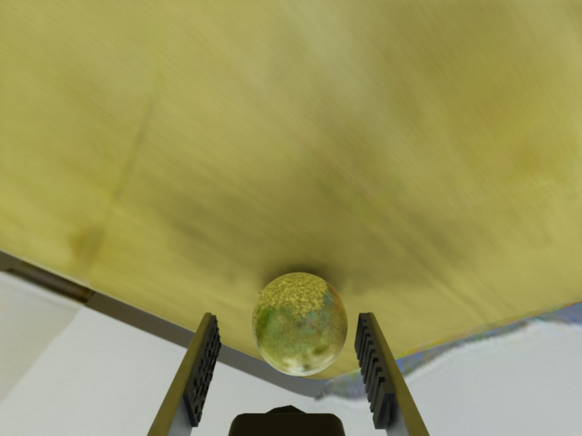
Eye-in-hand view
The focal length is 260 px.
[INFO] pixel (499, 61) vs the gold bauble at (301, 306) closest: pixel (499, 61)
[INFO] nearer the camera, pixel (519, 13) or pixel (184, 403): pixel (519, 13)
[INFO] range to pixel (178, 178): 12 cm
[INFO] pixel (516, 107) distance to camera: 9 cm
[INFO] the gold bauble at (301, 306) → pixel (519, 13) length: 12 cm
